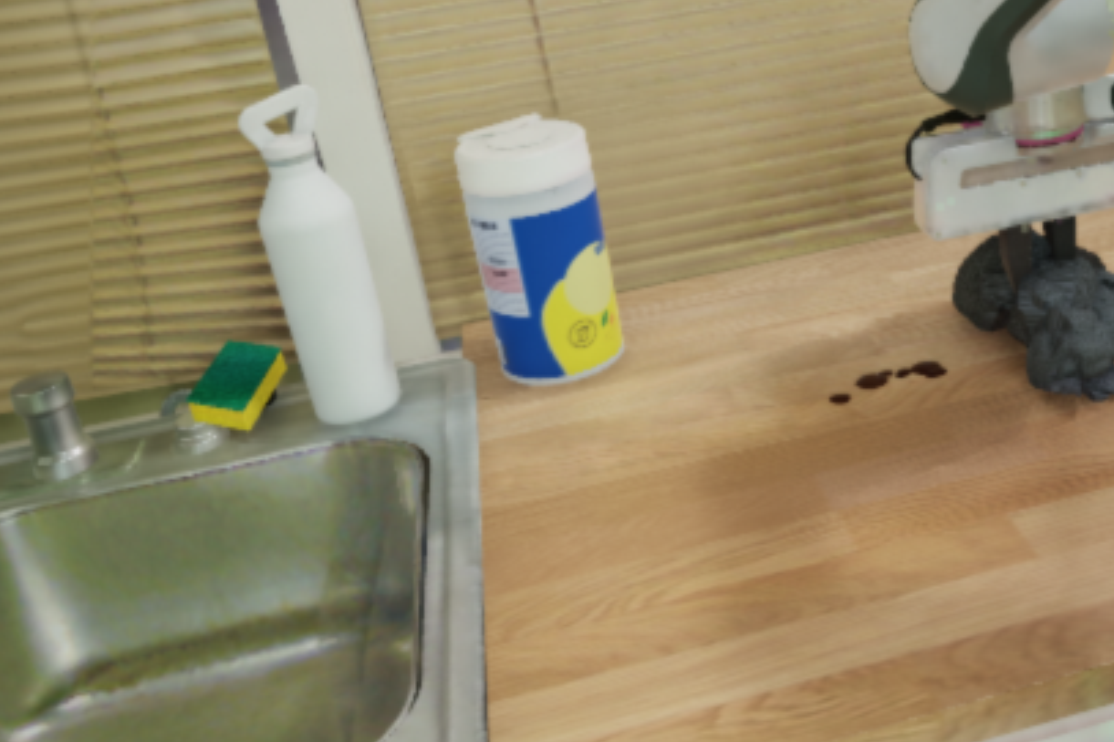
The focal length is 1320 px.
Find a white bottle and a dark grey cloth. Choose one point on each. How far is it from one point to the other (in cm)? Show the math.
White bottle: at (329, 231), depth ≈ 101.3 cm
Dark grey cloth: at (1087, 327), depth ≈ 96.3 cm
Difference in the image plane ≈ 57.5 cm
Depth difference = 101.3 − 96.3 = 5.0 cm
Straight-line distance = √(difference in the image plane² + depth difference²) = √(57.5² + 5.0²) = 57.7 cm
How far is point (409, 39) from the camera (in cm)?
116.5
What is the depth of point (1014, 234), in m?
1.01
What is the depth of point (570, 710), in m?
0.72
